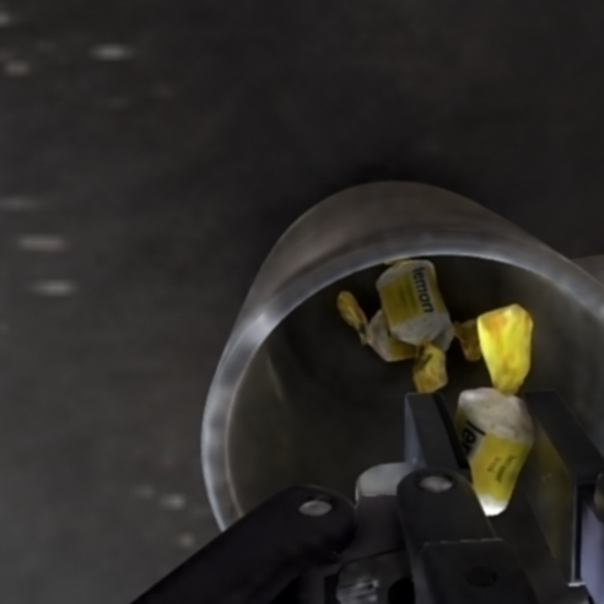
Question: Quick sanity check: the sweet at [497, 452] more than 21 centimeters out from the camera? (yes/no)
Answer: no

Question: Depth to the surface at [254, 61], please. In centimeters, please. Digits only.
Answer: 23.6

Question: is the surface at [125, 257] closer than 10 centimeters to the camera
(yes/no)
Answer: no

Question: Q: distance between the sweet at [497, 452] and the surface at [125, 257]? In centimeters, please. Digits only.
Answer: 14.2

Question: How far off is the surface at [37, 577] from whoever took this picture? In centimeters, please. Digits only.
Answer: 28.8

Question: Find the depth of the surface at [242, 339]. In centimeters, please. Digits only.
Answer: 14.8

